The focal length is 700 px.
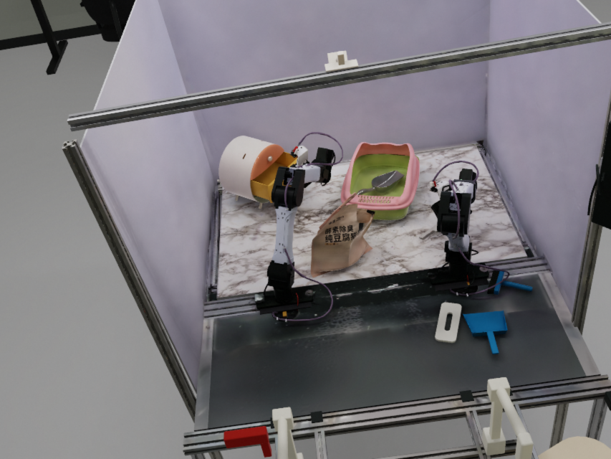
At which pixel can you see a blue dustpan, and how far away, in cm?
(491, 319), 227.4 cm

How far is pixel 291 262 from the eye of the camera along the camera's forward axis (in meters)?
2.39

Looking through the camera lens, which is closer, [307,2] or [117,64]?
[117,64]

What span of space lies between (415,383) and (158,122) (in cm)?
117.4

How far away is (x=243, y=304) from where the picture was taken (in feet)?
8.12

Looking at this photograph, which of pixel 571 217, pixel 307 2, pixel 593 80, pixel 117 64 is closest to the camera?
pixel 593 80

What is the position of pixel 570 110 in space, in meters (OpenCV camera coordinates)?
(0.761, -0.343, 2.031)

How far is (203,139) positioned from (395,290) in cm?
109.4

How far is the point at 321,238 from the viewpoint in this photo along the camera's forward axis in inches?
95.46

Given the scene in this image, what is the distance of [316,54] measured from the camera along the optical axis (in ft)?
9.04

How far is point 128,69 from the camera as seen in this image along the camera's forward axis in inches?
82.08

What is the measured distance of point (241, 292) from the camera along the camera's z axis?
2.52 metres

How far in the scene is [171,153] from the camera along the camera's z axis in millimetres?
2426

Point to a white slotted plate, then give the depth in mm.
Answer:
(441,334), 2246 mm

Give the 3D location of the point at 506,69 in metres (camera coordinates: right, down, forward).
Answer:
(0.736, -0.588, 2.593)

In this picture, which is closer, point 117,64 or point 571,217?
point 117,64

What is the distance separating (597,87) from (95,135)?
4.216 feet

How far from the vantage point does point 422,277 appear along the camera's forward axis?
245.7 cm

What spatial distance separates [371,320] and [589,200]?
0.78 metres
